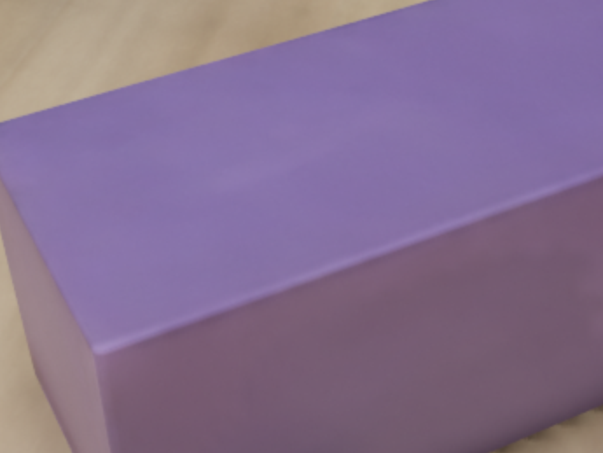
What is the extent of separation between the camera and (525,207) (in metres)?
0.100

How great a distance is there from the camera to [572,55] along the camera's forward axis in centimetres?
12.0

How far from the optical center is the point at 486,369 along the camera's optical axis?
0.113 meters

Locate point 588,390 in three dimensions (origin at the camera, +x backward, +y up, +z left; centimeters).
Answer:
(-12.6, -1.9, -3.3)

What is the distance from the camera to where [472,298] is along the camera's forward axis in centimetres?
10.5

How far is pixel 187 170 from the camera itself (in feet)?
0.342

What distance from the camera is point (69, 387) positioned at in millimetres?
106

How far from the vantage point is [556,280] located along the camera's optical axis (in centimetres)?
11.0

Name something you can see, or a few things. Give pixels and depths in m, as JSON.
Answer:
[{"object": "purple block", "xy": [374, 221], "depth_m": 0.098}]

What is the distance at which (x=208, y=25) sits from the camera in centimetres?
20.4
